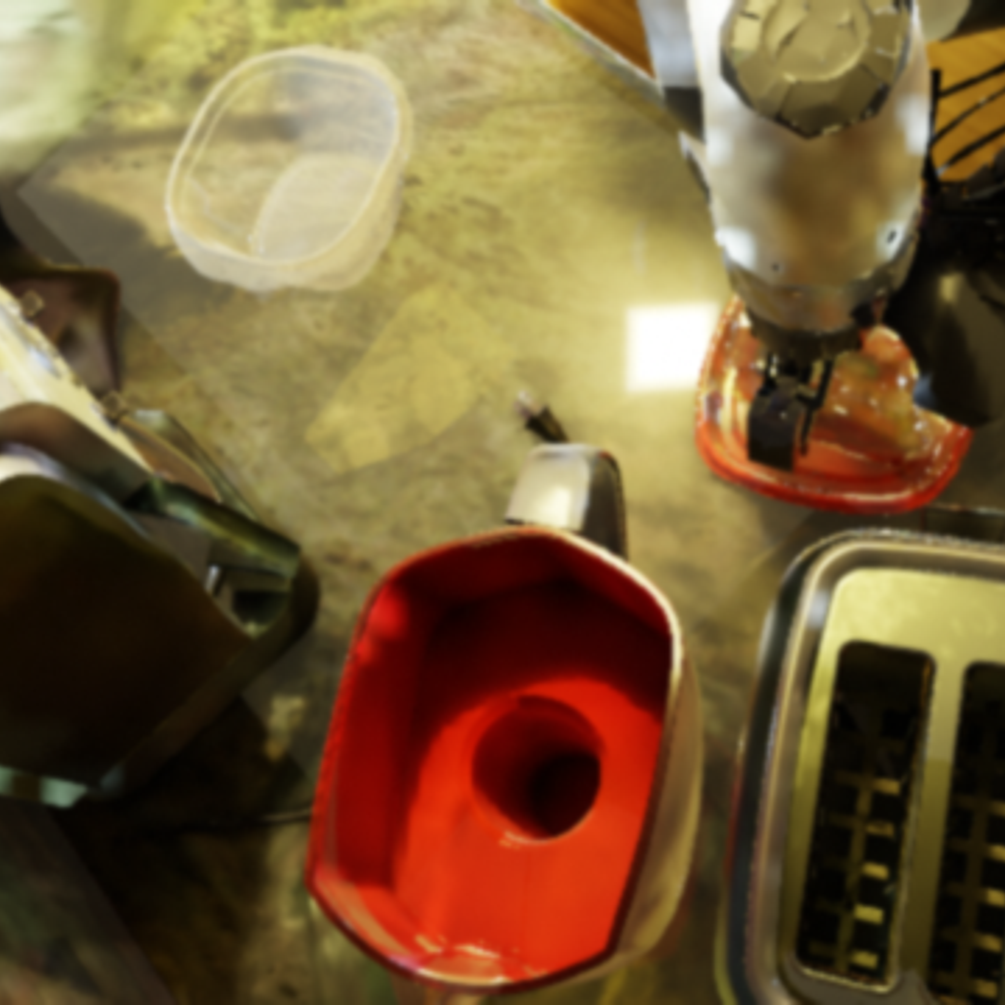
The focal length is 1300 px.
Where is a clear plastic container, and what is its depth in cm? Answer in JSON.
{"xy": [302, 163], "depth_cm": 96.5}
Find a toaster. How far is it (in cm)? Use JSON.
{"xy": [970, 869], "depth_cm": 59.2}
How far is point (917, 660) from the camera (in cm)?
57.9
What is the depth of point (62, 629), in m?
0.66
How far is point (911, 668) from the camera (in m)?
0.60
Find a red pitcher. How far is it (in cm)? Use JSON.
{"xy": [484, 674], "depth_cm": 63.1}
